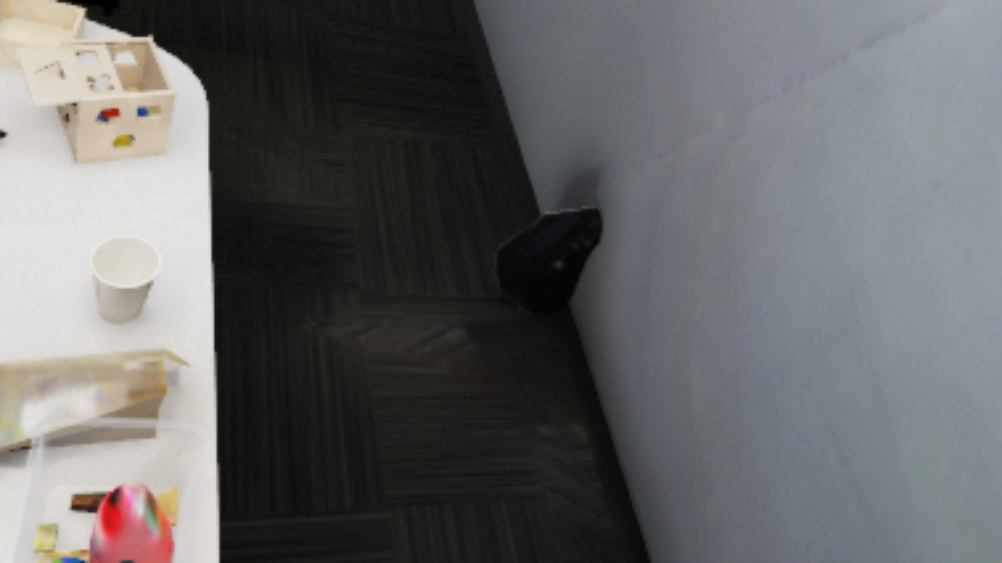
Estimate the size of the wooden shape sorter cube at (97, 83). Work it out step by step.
Actual size ≈ 19.4 cm
Edge pixels: (92, 40), (106, 160)
Size in pixels = √((106 - 92)² + (160 - 40)²) = 121 px
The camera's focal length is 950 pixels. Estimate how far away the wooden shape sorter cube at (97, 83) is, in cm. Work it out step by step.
Depth = focal length · actual size / size in pixels = 950 · 19.4 / 121 = 152.3 cm
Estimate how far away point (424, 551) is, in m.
2.093
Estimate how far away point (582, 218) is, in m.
2.546
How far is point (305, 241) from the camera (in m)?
2.576
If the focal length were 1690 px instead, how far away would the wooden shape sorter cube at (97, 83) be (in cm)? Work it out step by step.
Depth = focal length · actual size / size in pixels = 1690 · 19.4 / 121 = 271.0 cm
